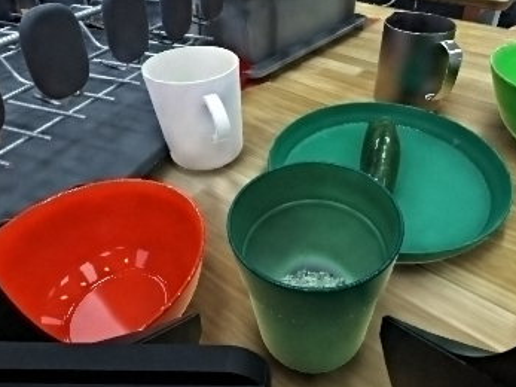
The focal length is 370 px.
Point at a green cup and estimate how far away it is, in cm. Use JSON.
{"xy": [323, 216], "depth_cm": 20.3}
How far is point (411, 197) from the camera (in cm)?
28.4
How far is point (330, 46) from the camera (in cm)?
54.8
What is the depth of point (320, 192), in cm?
19.7
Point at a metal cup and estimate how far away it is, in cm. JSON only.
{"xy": [415, 70], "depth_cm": 35.9}
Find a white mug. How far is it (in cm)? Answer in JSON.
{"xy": [207, 122], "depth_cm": 28.0}
